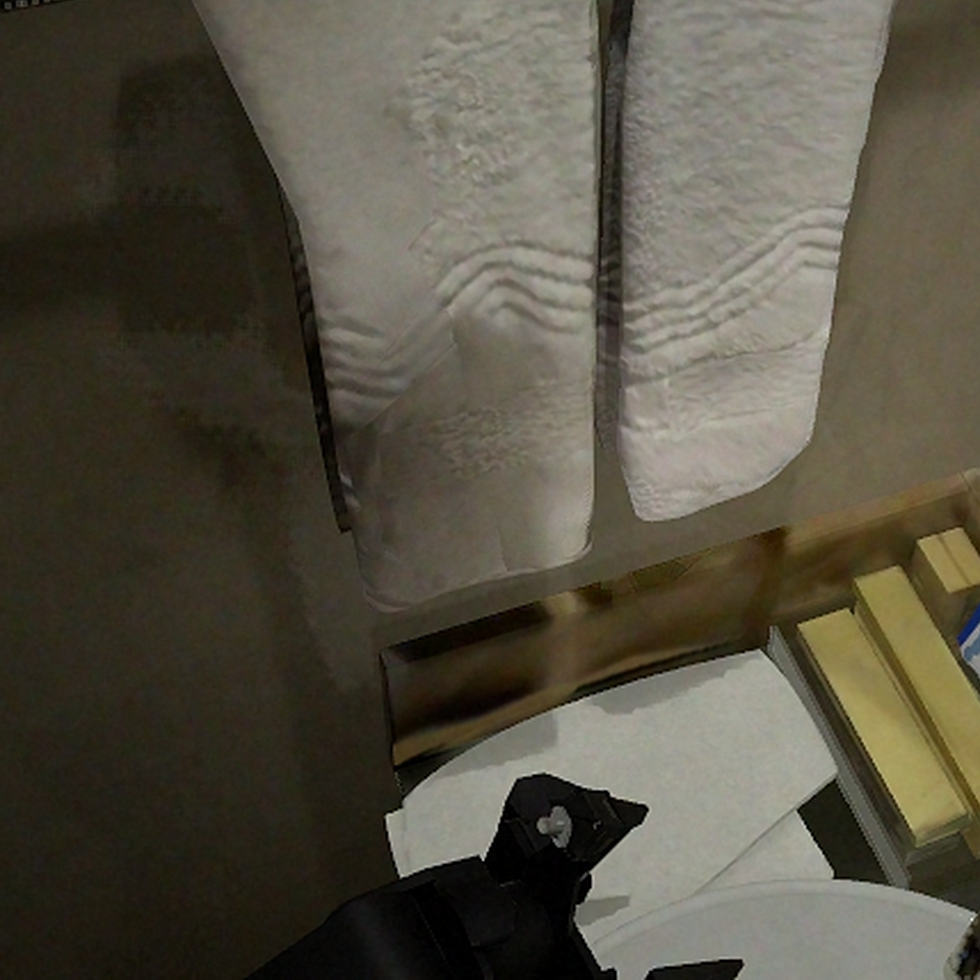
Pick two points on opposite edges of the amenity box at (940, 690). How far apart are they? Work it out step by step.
Actual size ≈ 3.6 cm
Endpoints: (916, 704), (965, 676)
Size in the image = √((965 - 916)² + (704 - 676)²) = 56 px
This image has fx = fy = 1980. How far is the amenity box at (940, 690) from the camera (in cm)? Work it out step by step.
Distance from the camera = focal length · actual size / size in the image = 1980 · 3.6 / 56 = 127.3 cm
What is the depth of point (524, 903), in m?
0.97
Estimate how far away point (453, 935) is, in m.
0.95
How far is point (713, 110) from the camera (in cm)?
84.5
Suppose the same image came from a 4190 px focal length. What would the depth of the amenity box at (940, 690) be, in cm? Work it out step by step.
Distance from the camera = focal length · actual size / size in the image = 4190 · 3.6 / 56 = 269.4 cm
